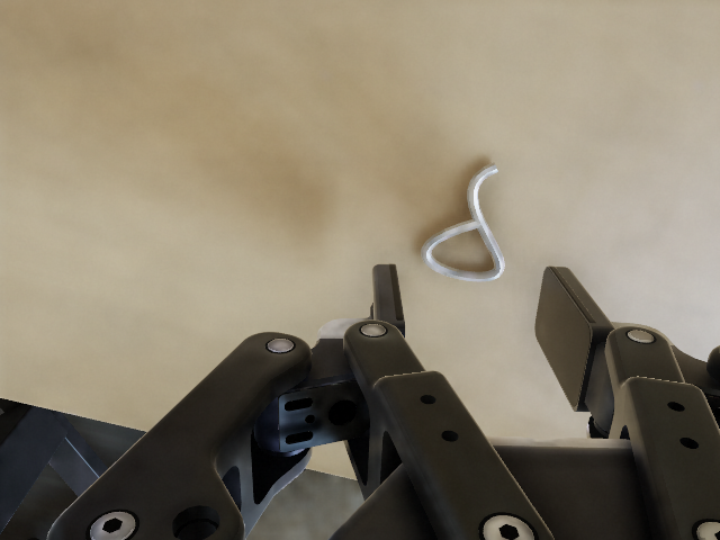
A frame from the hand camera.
camera to the spot at pixel column 475, row 36 longer than camera to the spot at pixel column 152, row 309? (Y/N)
N

How far is the spot at pixel column 294, row 54 from where the picture was taken in centimetres? No need to be exact.
16 centimetres

I'd like the distance from the camera to the spot at pixel column 630, row 161. I need it in centimetres. No need to be exact.
17 centimetres

how far apart the spot at pixel column 630, row 161 and the spot at pixel column 707, row 141
I need it in centimetres. No need to be exact.
2 centimetres

How far is the spot at pixel column 188, row 199 from me, looking through this camera in centimetres? No need to be exact.
18 centimetres

